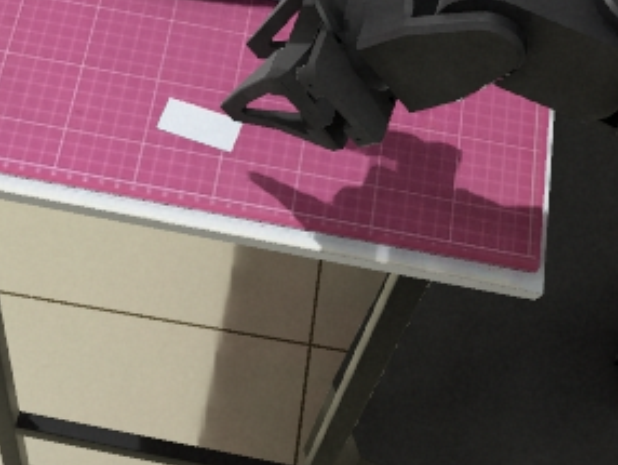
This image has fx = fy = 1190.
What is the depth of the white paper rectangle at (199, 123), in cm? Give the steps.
Actual size: about 5.0 cm
Edges: (162, 112), (237, 136)
Size in pixels = sqrt((237 - 162)^2 + (136 - 112)^2) = 79 px
Distance = focal length * actual size / size in pixels = 1190 * 5.0 / 79 = 75.3 cm
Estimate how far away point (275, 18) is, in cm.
70.6
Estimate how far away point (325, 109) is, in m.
0.658
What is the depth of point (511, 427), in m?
1.253
